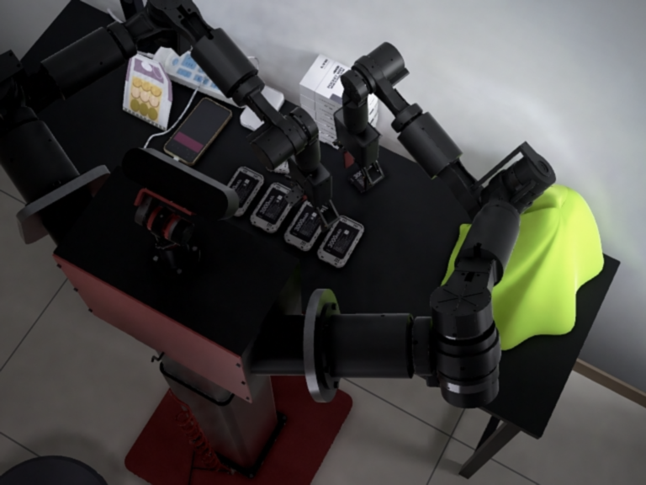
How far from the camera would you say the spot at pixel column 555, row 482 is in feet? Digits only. 7.8
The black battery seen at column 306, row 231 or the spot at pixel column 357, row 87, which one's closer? spot at pixel column 357, row 87
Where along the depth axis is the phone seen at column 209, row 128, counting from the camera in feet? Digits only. 6.3
